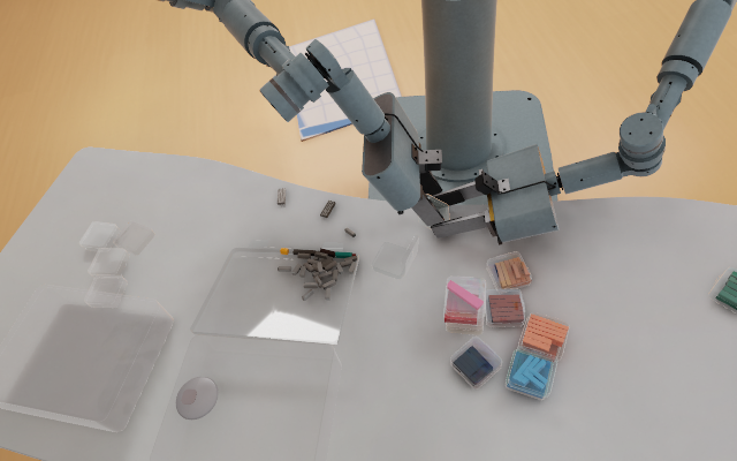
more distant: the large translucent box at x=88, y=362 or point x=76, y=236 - point x=76, y=236
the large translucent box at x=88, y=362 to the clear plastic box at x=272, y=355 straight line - 25.8 cm
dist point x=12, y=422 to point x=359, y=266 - 56.5 cm
